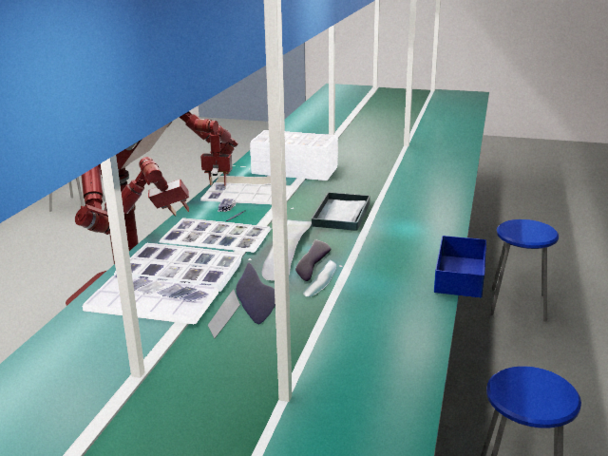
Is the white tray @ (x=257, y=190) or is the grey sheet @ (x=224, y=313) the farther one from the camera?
white tray
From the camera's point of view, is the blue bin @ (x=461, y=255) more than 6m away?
No
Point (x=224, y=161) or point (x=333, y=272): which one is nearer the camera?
point (x=333, y=272)
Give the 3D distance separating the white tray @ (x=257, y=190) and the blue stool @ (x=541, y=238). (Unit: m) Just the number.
1.48
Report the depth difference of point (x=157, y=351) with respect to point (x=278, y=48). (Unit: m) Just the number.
0.63
